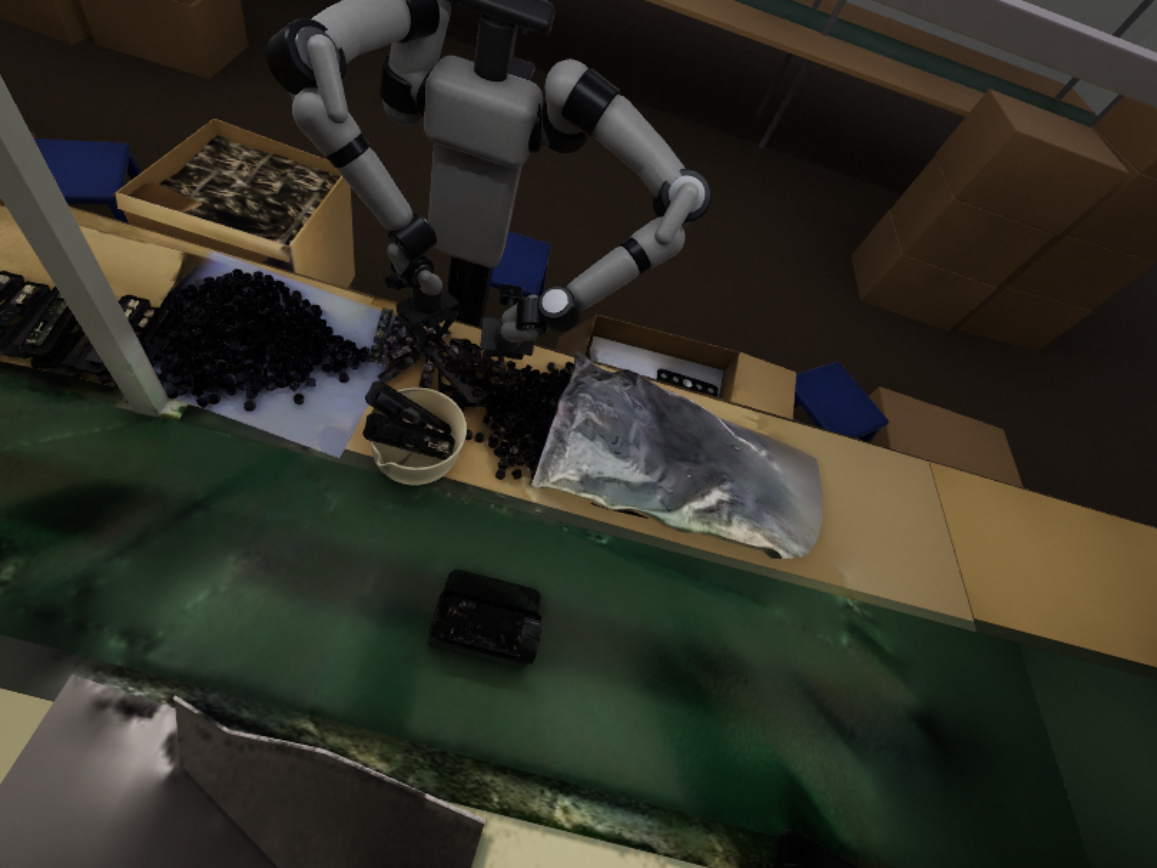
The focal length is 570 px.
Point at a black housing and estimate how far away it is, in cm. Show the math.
Pixel: (513, 635)
Edge pixels: (436, 606), (541, 632)
Size in pixels = √((541 - 436)² + (632 - 606)²) = 108 px
Actual size ≈ 17.5 cm
Depth = focal length · actual size / size in pixels = 570 · 17.5 / 108 = 92.4 cm
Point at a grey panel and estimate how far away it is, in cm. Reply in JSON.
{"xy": [347, 822], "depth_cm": 77.3}
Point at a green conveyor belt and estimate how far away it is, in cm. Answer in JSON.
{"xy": [964, 728], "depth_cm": 107.9}
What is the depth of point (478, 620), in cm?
93.1
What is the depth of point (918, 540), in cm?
131.7
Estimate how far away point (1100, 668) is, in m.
1.237
